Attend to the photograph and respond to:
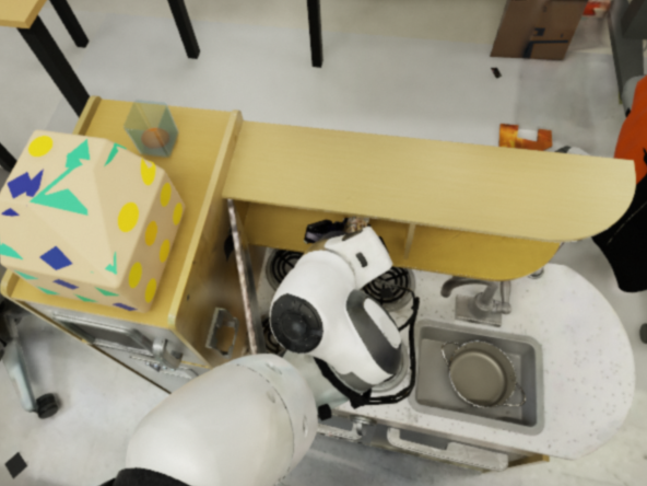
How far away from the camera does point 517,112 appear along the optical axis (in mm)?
2104

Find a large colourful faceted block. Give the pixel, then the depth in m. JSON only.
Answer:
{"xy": [53, 233], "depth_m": 0.651}

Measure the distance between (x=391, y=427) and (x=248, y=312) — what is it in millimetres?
596

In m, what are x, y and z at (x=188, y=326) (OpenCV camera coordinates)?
(-0.204, 0.122, 0.809)

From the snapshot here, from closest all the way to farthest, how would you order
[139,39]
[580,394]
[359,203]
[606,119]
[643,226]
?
[359,203], [580,394], [643,226], [606,119], [139,39]

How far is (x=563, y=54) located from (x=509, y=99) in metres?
0.290

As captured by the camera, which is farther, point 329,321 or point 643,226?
point 643,226

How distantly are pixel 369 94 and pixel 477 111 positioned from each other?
0.414 meters

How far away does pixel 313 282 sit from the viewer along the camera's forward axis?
2.166 feet

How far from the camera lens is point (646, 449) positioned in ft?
5.382

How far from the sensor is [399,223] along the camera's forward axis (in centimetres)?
103.3

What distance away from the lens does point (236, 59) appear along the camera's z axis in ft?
7.461

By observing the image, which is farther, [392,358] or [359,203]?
[359,203]

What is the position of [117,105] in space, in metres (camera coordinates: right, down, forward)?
(-0.377, -0.250, 0.928)

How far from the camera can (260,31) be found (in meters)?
2.338

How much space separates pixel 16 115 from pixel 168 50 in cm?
72.6

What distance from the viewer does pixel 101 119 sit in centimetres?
91.7

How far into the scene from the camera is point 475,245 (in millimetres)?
1010
